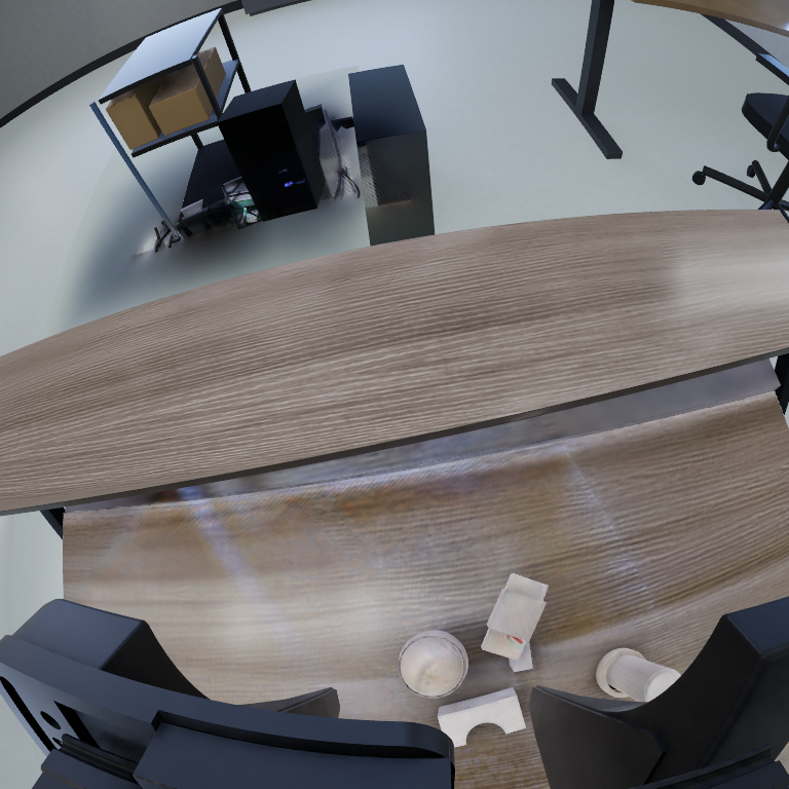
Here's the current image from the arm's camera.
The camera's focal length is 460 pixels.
Taken left-right from the claw, the light wooden arch block at (459, 721) is located 2.2 cm right.
The left-right offset of point (289, 569) with respect to the end effector is 12.3 cm left.
Lining up the fingers on point (669, 419) means moving them 22.7 cm right and 2.2 cm up.
To bring the tool in line with point (525, 436), nudge it right.
